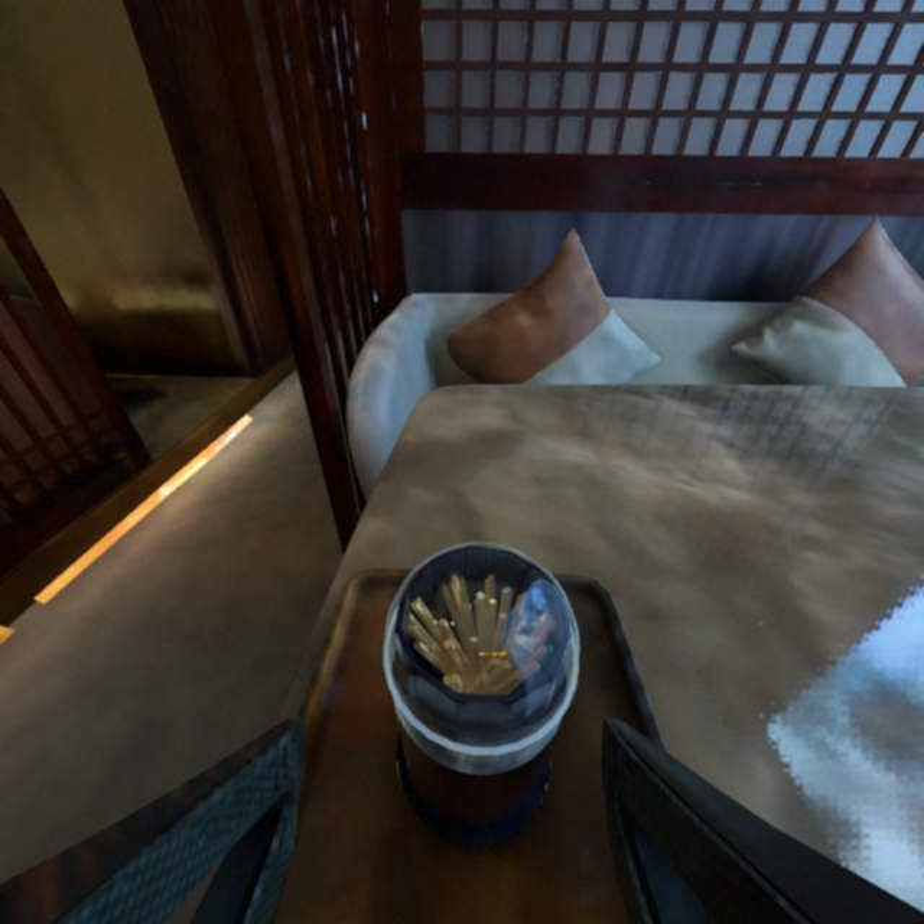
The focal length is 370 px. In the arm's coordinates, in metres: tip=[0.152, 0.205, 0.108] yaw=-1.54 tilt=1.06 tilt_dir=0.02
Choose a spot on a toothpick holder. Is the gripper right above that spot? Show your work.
Toothpick holder: at (464, 823)
Spot straight below the gripper: (450, 809)
Error right in the picture ~ 0.004 m
Error up in the picture ~ -0.004 m
Picture right, in the arm's axes = (cos(yaw), sin(yaw)) = (cos(-1.54), sin(-1.54)) = (0.031, -1.000)
Picture up, in the arm's axes = (-sin(yaw), cos(yaw)) = (1.000, 0.031)
Move = error right * picture right + error up * picture up = 0.004 * (0.031, -1.000) + (-0.004) * (1.000, 0.031) = (-0.004, -0.004) m
Target = tip + move = (0.152, 0.205) + (-0.004, -0.004) = (0.148, 0.201) m
Distance to move = sqrt((-0.004)**2 + (-0.004)**2) = 0.006 m
Lined up (within 0.02 m)? 0.006 < 0.02, so yes
